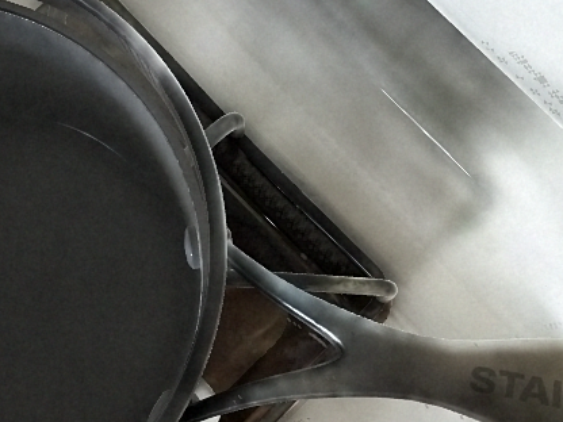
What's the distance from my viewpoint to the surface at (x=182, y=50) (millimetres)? 312 mm
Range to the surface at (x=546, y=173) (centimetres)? 27.3 cm
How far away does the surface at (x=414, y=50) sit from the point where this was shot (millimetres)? 279 mm
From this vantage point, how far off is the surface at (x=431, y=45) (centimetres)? 26.9 cm
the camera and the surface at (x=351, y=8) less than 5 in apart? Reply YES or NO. NO
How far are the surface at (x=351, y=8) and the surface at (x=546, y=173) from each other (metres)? 0.108 m
